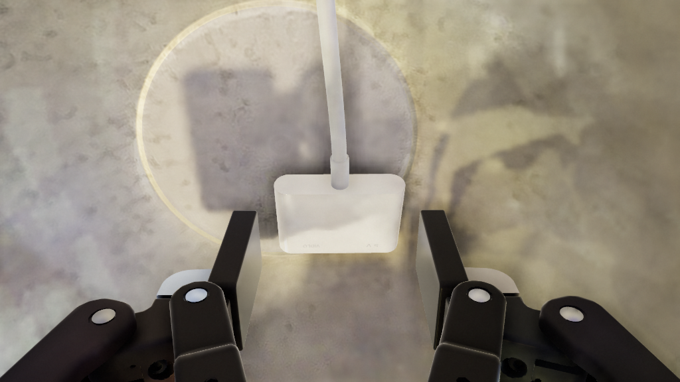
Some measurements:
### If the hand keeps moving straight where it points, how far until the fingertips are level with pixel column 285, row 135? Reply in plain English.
The along-axis distance from the fingertips to pixel column 285, row 135 works out to 6mm.

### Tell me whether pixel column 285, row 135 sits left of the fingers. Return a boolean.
true

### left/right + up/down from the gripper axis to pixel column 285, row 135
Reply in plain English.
The sideways and vertical offset from the gripper's axis to pixel column 285, row 135 is 16mm to the left and 30mm up.

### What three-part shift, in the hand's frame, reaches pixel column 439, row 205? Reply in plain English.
Relative to the jaws and in their own frame, pixel column 439, row 205 is 32mm to the right, 7mm up and 6mm forward.

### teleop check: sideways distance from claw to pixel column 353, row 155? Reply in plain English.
Centering the tool tip on pixel column 353, row 155 calls for a sideways translation of 4mm to the right.

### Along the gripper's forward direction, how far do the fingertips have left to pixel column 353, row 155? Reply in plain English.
Depth-wise, along the approach, pixel column 353, row 155 lies in front of the fingers by 8mm.

